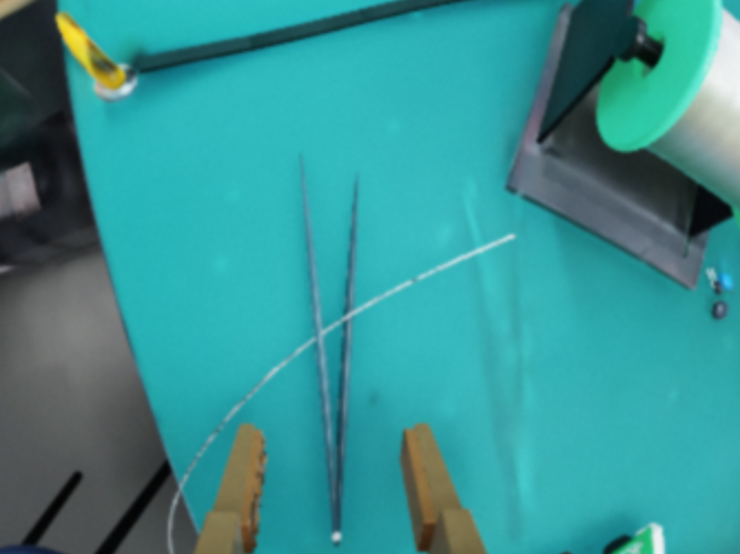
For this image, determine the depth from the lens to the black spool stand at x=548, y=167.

0.172 m

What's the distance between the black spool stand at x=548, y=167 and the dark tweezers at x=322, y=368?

0.108 m

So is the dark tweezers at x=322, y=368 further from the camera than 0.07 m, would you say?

yes

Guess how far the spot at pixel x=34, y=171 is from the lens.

0.679 m

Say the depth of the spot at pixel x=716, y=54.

0.093 m

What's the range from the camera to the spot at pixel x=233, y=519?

0.094 m

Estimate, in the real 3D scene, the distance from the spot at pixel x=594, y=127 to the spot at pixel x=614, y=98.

0.046 m

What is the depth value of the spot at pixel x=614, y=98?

0.132 m

